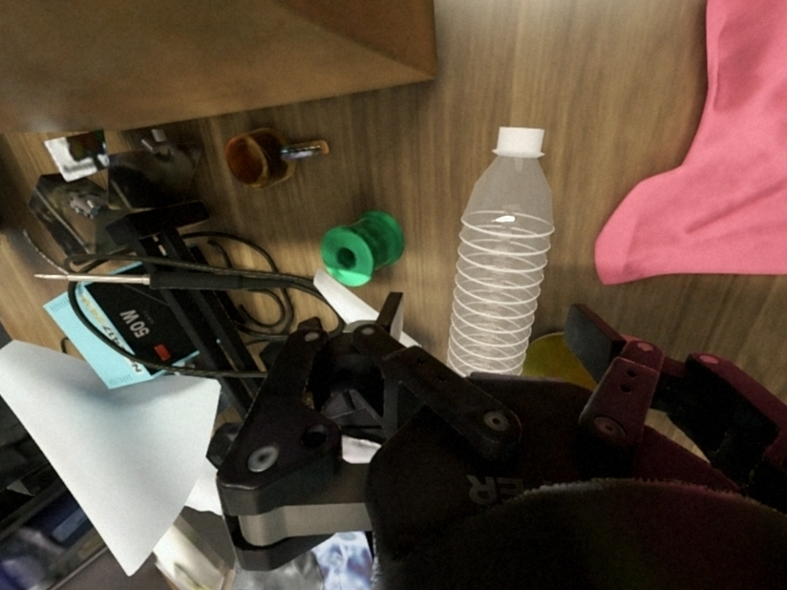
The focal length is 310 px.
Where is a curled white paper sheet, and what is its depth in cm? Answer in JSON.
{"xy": [107, 437], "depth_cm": 31.2}
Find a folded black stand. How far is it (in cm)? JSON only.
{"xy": [130, 232], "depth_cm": 27.1}
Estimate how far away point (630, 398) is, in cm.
8.1
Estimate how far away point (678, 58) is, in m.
0.178
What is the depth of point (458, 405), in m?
0.075
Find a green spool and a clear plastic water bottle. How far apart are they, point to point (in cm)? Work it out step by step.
Green spool: pixel (350, 267), depth ≈ 25.9 cm
Clear plastic water bottle: pixel (522, 223), depth ≈ 18.4 cm
Gap in the image plane ≈ 12.2 cm
Depth gap = 25.9 − 18.4 = 7.5 cm
Distance = √(gap in the image plane² + depth gap²) = √(12.2² + 7.5²) = 14.3 cm
